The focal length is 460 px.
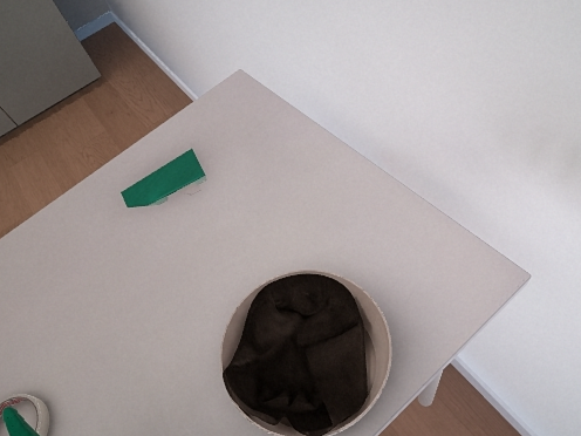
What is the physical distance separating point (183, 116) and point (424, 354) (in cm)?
62.3

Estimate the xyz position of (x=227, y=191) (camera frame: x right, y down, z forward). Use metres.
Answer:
(-0.106, -0.044, 0.783)

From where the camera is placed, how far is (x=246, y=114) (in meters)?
0.879

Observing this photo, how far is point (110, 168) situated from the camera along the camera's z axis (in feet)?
2.848

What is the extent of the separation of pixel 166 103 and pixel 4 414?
72.07 inches

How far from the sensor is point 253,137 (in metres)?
0.842

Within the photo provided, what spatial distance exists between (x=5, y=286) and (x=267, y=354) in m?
0.480

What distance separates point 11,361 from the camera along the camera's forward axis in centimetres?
67.9

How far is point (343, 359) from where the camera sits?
0.581 meters

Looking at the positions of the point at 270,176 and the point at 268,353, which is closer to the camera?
the point at 268,353

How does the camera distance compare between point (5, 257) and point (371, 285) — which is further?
point (5, 257)

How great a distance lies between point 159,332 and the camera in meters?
0.661

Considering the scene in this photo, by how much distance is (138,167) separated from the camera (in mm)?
856

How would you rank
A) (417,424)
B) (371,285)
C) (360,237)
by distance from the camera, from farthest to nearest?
(417,424) → (360,237) → (371,285)

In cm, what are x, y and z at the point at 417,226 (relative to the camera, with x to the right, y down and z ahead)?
(18.5, 1.3, 67.9)

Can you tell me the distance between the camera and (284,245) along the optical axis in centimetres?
70.3

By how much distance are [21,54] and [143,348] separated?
184.1 centimetres
